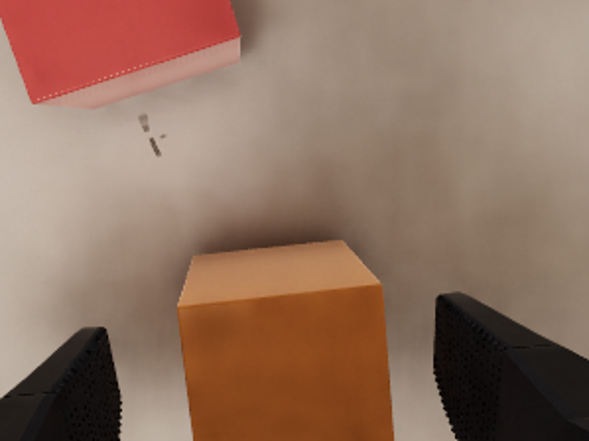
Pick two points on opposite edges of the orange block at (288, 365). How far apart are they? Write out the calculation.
Real size ~ 4.0 cm
Edges: (185, 376), (388, 355)
Apparent size = sqrt((388 - 185)**2 + (376 - 355)**2) = 204 px
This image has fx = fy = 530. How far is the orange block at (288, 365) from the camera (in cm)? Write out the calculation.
Depth = focal length * real size / apparent size = 530 * 4.0 / 204 = 10.4 cm
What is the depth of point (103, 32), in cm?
9.4
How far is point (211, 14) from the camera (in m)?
0.094
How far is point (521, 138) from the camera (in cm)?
13.8
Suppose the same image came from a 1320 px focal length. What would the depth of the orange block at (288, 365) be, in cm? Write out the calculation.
Depth = focal length * real size / apparent size = 1320 * 4.0 / 204 = 25.9 cm
